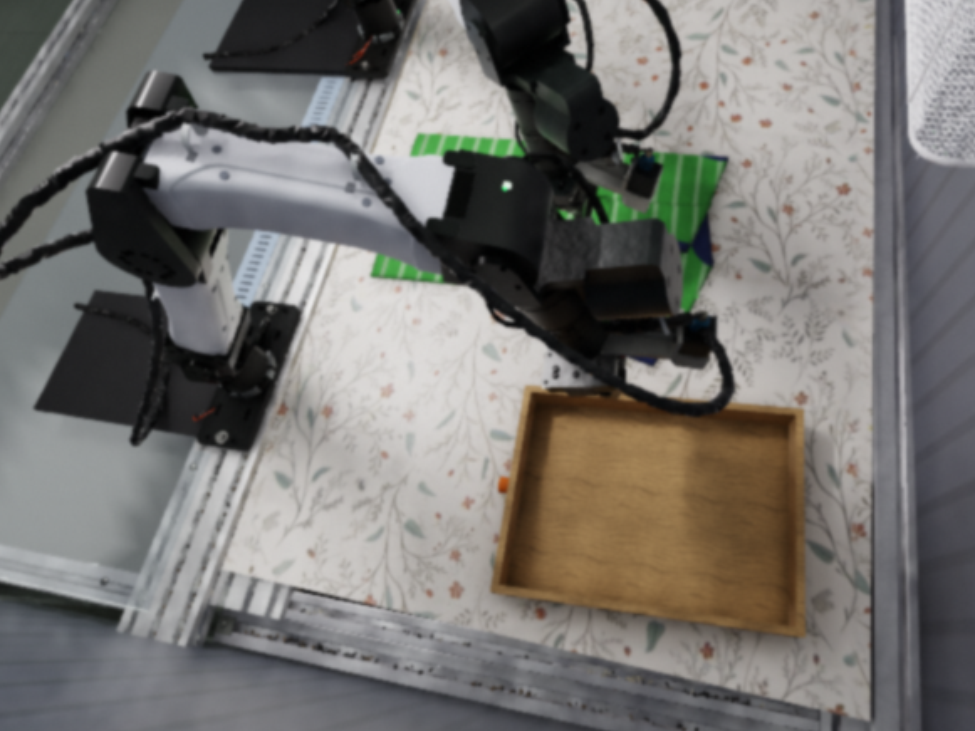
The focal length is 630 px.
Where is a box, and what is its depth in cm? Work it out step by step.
Position in the image: (715, 560)
Endpoints: (505, 498), (805, 523)
Apparent span = sqrt((805 - 505)**2 + (523 - 498)**2) = 301 px
True span ~ 30.5 cm
Depth = focal length * true span / apparent span = 630 * 30.5 / 301 = 63.8 cm
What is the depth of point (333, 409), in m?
0.773
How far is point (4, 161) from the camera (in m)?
1.063
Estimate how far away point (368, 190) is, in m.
0.381
